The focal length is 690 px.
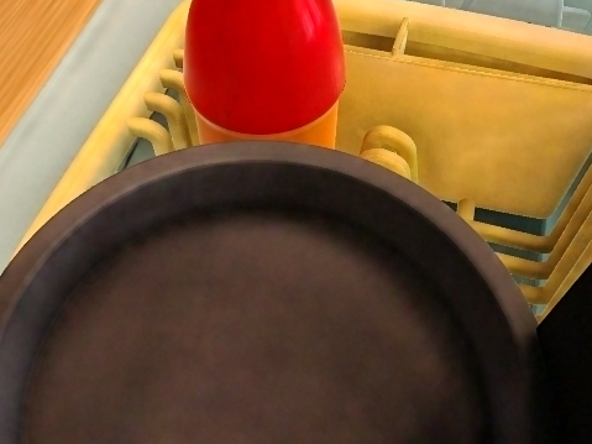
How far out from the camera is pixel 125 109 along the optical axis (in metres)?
0.16

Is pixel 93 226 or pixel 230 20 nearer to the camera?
pixel 93 226

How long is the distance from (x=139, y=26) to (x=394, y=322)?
0.14 m

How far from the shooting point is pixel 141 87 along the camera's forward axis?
168mm

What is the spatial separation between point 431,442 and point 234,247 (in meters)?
0.04

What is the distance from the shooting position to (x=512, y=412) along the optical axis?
78 mm

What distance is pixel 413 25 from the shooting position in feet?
0.61

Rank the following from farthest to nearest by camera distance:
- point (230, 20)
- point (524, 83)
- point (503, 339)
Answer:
point (524, 83) > point (230, 20) > point (503, 339)

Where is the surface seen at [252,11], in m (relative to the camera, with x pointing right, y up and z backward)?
(-0.008, 0.038, -0.123)

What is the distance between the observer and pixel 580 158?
185 millimetres

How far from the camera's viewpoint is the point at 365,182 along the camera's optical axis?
89 millimetres

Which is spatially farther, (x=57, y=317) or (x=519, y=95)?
(x=519, y=95)

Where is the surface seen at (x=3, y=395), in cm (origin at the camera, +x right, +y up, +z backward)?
(-3.3, -2.0, -7.6)

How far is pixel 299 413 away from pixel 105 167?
9.3 cm

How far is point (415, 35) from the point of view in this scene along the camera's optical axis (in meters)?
0.19

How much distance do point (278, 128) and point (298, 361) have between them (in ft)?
0.21

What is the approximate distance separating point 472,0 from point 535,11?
0.02 metres

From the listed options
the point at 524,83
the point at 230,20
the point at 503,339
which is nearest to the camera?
the point at 503,339

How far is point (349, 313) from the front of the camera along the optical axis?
0.09 m

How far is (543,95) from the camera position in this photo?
0.18m

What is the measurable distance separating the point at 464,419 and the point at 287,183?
0.123 feet

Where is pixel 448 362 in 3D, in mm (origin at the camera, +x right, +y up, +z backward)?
(19, -18, -87)

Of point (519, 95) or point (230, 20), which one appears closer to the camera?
point (230, 20)
